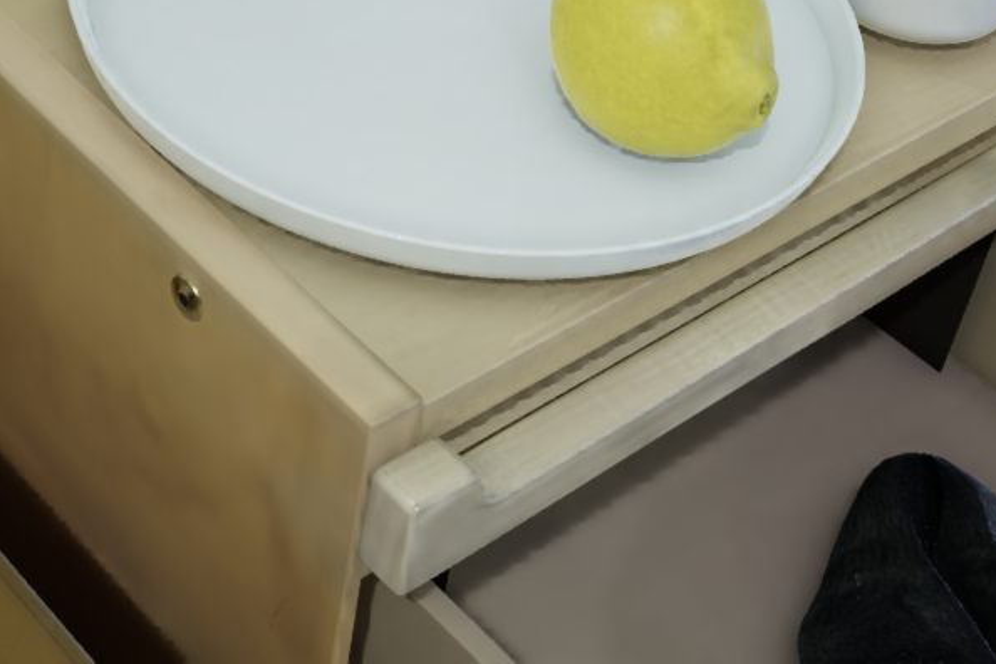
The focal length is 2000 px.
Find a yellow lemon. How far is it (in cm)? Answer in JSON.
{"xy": [678, 5], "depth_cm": 58.8}
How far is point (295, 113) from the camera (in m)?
0.620
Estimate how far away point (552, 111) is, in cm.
64.0
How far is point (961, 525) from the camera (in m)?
0.726
